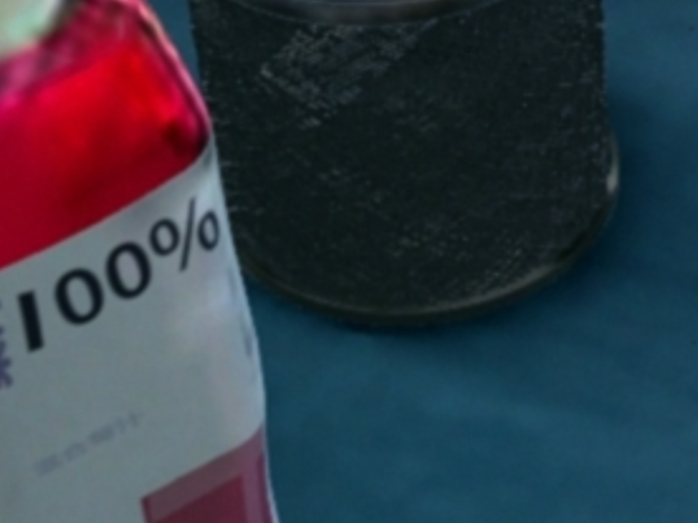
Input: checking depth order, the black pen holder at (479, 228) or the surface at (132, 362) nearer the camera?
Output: The surface at (132, 362)
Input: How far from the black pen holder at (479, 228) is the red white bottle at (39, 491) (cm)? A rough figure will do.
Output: 15 cm
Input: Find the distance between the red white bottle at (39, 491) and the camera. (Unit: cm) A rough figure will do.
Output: 53 cm
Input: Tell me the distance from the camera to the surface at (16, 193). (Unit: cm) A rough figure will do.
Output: 49 cm
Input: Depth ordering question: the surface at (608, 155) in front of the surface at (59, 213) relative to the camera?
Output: No
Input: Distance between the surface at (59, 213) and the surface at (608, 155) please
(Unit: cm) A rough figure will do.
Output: 22 cm
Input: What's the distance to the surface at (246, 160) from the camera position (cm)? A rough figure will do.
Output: 66 cm
